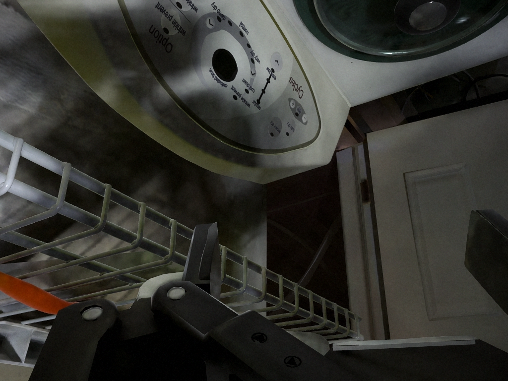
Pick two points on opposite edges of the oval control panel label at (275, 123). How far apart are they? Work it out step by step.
Real size ≈ 2.2 cm
Endpoints: (275, 116), (275, 137)
Size in pixels = 137 − 116 = 21 px
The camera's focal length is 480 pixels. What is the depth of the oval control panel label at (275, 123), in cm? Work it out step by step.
Depth = focal length × real size / size in pixels = 480 × 2.2 / 21 = 50.3 cm
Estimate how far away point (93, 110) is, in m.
0.697
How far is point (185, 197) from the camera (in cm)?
83.1
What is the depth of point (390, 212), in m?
1.733
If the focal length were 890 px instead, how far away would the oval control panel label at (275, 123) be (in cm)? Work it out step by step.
Depth = focal length × real size / size in pixels = 890 × 2.2 / 21 = 93.2 cm
